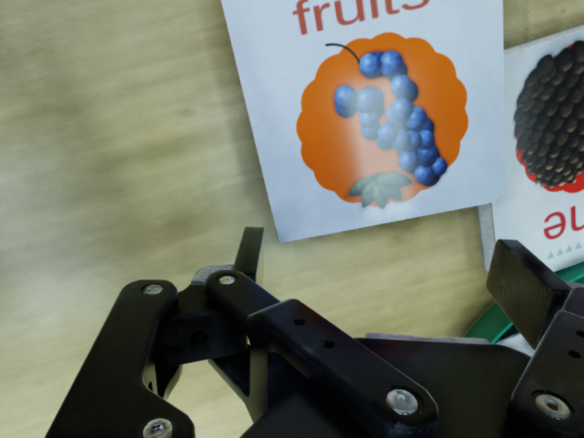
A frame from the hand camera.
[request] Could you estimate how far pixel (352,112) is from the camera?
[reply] ~5.7 inches
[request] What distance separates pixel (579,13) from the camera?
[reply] ~6.5 inches
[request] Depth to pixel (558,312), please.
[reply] ~3.8 inches
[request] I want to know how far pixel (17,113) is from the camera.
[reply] ~5.8 inches
